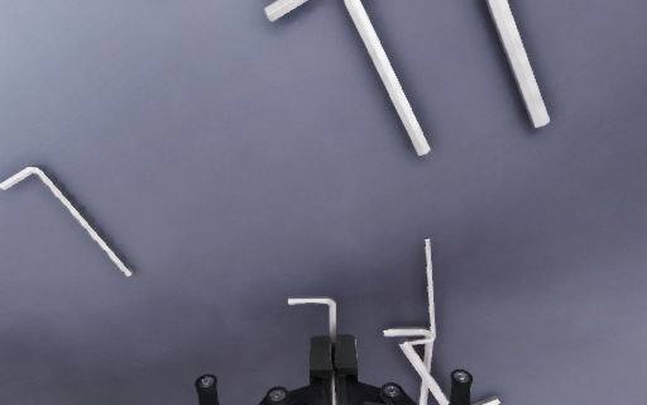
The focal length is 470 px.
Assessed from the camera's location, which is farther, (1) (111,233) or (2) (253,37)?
(1) (111,233)

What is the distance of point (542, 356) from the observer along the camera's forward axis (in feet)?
0.739

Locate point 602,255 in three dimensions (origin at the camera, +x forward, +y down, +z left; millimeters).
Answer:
(200, 22, -119)

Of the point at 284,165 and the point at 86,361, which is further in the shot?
the point at 86,361

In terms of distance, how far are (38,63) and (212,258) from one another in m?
0.098

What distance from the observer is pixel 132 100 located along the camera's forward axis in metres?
0.172

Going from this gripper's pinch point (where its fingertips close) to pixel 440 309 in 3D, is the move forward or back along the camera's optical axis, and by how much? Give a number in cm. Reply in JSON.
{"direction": "forward", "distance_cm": 2.9}

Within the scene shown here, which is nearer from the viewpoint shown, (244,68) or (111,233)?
(244,68)

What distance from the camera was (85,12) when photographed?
15.9cm

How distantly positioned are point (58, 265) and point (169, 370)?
0.073m

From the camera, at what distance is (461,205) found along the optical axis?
7.49 inches

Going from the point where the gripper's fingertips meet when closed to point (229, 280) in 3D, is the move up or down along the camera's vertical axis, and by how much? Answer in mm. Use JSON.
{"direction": "up", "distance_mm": 23}

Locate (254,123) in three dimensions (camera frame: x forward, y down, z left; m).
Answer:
(0.176, -0.030, 0.026)

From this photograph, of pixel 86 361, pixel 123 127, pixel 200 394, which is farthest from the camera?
pixel 86 361

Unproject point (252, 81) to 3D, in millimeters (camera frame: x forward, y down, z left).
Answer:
(169, -43, 26)

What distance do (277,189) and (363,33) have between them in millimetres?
68

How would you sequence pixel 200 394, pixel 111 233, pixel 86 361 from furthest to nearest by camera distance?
pixel 86 361, pixel 111 233, pixel 200 394

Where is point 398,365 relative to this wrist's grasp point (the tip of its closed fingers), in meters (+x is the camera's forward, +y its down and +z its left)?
(0.044, 0.021, -0.033)

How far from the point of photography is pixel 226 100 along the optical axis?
172 mm

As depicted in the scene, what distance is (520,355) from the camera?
8.86 inches

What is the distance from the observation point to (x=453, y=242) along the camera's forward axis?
0.649 ft

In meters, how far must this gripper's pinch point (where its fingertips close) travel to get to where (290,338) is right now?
0.042

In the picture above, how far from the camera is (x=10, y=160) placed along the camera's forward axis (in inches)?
7.21

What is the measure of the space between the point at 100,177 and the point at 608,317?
229 mm

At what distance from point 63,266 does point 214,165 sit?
3.34 inches

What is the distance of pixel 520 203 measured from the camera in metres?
0.190

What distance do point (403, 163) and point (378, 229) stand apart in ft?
0.100
